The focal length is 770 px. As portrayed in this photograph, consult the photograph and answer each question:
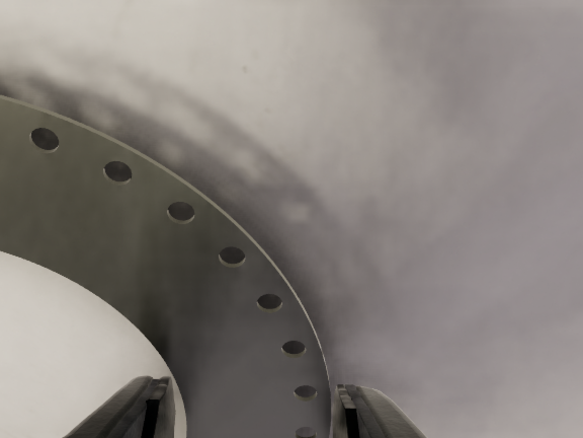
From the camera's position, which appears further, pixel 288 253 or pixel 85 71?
pixel 288 253

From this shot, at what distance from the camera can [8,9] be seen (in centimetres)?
11.6

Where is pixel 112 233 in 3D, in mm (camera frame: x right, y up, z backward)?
(-28, -2, -120)

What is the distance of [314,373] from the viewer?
13.9 centimetres

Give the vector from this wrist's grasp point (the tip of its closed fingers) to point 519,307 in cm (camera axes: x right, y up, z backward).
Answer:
(5.1, 1.2, -0.7)

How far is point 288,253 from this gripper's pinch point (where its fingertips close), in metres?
0.023

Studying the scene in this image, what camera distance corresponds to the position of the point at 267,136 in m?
0.128

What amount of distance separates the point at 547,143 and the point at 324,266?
0.045 metres

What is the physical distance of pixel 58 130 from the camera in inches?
4.32

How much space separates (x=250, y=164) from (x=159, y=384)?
1.67 inches

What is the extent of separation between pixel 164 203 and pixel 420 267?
2.03 inches

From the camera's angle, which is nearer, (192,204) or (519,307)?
(192,204)

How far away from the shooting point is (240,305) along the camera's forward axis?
129 millimetres

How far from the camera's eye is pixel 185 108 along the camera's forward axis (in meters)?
0.125

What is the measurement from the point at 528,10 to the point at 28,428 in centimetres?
13.6

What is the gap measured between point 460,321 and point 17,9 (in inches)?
3.81

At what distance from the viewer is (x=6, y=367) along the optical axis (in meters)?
0.162

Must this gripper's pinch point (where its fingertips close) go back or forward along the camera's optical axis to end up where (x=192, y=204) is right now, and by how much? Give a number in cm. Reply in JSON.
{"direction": "back", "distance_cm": 2.4}

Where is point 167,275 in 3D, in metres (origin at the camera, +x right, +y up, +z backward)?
(-0.020, -0.009, -0.125)

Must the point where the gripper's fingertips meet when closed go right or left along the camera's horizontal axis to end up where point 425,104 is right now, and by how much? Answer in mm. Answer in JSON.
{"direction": "right", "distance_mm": 29}

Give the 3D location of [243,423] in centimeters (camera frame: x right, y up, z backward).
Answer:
(-0.9, -3.9, -14.6)

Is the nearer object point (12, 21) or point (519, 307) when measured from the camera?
point (12, 21)

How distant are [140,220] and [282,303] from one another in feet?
0.091

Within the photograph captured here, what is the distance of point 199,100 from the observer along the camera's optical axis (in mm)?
125

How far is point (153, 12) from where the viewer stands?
116 millimetres
